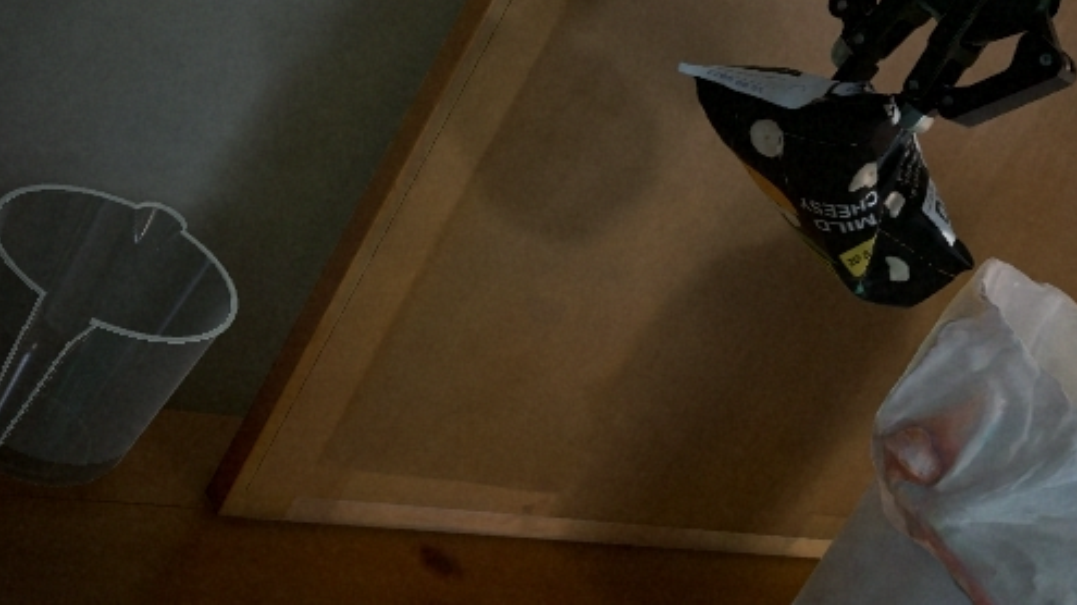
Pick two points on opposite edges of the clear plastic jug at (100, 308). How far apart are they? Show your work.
Actual size ≈ 15.8 cm
Opposite edges: (100, 191), (100, 478)
Apparent size = 478 − 191 = 287 px
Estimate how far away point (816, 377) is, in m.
1.147
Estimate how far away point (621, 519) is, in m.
1.115
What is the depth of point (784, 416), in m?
1.152
